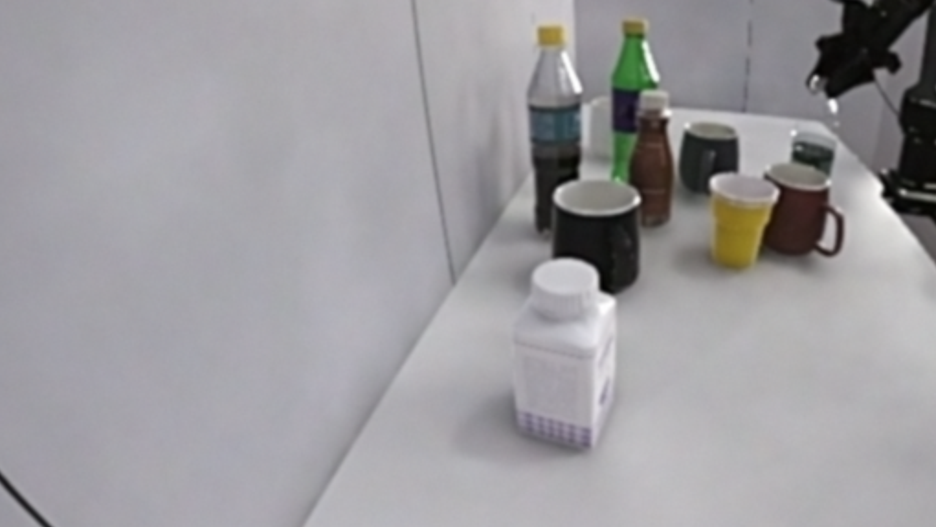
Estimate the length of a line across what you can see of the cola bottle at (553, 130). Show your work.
Physical size: about 5.7 cm
Opposite edges: (529, 130), (581, 130)
Size in pixels = 581 - 529 = 52 px
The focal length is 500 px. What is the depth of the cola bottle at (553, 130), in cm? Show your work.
Depth = focal length * physical size / size in pixels = 500 * 5.7 / 52 = 54.8 cm
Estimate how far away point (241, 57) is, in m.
0.215
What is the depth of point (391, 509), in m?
0.290
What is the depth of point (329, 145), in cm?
30.2
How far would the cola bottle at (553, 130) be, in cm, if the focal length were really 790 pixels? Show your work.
Depth = focal length * physical size / size in pixels = 790 * 5.7 / 52 = 86.6 cm
